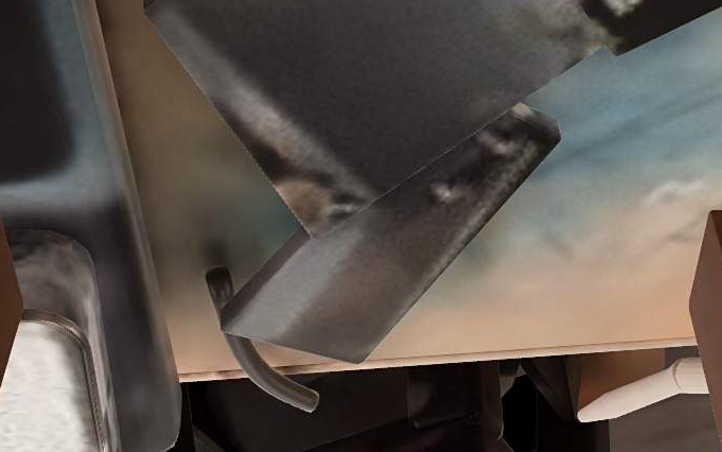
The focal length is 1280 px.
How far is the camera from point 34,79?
155mm

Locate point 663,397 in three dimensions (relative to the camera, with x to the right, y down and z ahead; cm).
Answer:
(6.9, 3.9, 29.4)

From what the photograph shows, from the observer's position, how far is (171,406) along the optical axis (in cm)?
21.7

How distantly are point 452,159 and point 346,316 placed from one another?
0.098 feet

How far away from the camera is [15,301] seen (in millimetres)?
140

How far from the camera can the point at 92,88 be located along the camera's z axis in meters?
0.16

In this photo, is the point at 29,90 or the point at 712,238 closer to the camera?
the point at 712,238

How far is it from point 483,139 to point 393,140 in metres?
0.02

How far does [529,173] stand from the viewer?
193mm

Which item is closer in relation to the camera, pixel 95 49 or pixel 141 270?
pixel 95 49

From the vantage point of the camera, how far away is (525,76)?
178 mm

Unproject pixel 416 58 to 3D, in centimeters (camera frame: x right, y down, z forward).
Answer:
(0.7, -2.2, 17.1)

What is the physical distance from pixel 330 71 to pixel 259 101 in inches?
0.40

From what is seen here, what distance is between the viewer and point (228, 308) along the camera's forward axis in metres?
0.20

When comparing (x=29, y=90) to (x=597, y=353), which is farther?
(x=597, y=353)

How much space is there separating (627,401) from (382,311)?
124 millimetres

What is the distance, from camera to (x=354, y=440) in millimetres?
1003
